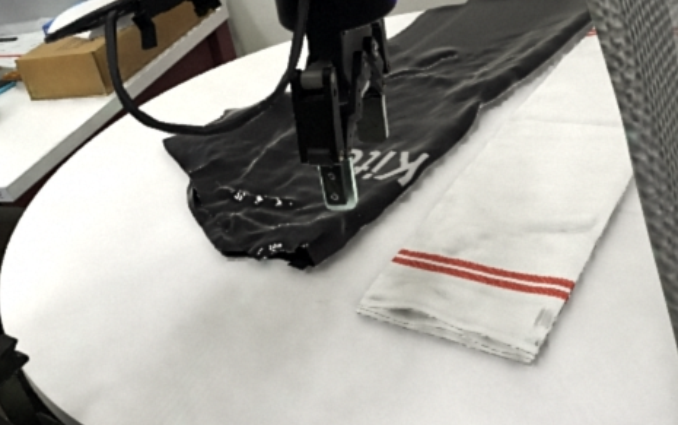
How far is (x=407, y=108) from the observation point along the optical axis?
873mm

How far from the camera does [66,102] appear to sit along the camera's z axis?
1.179 m

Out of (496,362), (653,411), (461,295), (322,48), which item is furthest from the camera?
(461,295)

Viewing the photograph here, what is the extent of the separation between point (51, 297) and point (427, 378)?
38.5cm

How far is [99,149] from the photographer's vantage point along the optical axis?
96.7cm

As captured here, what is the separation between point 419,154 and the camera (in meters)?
0.752

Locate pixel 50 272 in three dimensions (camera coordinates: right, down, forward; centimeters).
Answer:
(-30.7, 6.4, 71.8)

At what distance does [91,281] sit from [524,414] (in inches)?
16.81

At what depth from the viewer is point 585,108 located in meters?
0.791

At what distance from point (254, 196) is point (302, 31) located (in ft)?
1.307

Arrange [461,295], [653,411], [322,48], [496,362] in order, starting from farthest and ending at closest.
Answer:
[461,295] → [496,362] → [653,411] → [322,48]

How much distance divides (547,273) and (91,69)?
85.3 centimetres

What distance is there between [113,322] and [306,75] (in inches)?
13.70

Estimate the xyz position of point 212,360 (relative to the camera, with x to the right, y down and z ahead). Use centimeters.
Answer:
(-10.4, 11.8, 56.7)

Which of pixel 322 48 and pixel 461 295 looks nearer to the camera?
pixel 322 48

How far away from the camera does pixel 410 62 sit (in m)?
0.994

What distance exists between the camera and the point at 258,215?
72.3 cm

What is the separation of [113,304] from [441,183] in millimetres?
345

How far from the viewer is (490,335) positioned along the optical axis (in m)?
0.524

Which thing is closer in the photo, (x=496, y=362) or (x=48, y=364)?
(x=496, y=362)

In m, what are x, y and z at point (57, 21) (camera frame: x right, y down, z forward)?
(-0.573, -0.389, 1.351)

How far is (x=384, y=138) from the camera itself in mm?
532
